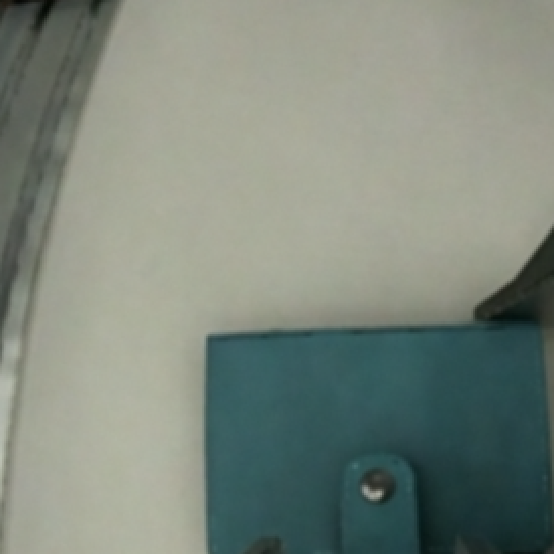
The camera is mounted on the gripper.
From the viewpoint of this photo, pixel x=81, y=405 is 0.228 metres away.
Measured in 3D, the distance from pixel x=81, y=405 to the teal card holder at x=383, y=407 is 0.110 metres.
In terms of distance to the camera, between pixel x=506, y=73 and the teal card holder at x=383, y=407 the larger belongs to pixel x=506, y=73.
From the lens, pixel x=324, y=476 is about 0.187 metres away.
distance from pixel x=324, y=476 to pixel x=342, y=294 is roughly 0.066 metres
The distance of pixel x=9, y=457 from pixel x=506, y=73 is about 0.243 metres.
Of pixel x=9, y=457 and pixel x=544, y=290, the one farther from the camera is pixel x=9, y=457.
